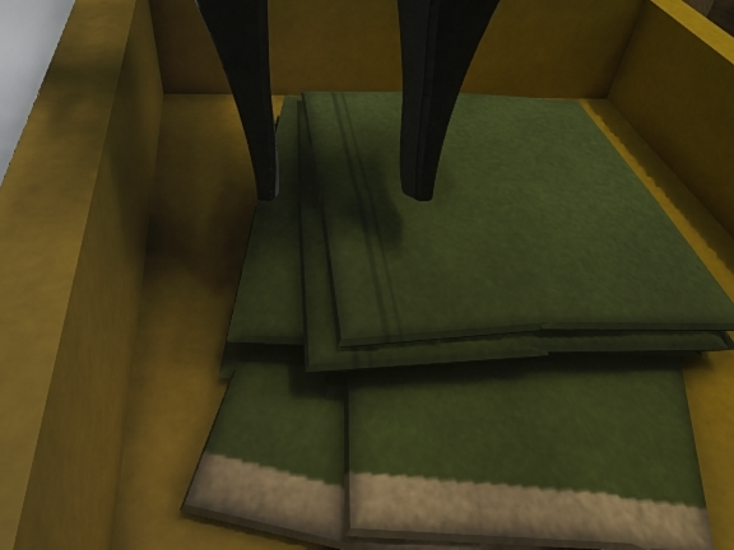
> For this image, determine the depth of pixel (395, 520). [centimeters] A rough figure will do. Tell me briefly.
16 centimetres, roughly.
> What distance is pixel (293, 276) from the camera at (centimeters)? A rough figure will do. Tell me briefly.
Somewhere near 20 centimetres.
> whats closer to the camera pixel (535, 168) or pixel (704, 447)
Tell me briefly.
Pixel (704, 447), by the look of it.
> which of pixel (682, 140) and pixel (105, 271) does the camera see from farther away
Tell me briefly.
Pixel (682, 140).
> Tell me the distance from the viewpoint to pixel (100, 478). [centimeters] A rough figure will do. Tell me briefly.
The depth is 15 centimetres.
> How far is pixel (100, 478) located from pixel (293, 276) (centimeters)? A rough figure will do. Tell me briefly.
Just about 8 centimetres.
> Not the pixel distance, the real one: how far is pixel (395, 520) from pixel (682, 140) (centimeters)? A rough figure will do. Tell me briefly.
Approximately 25 centimetres.
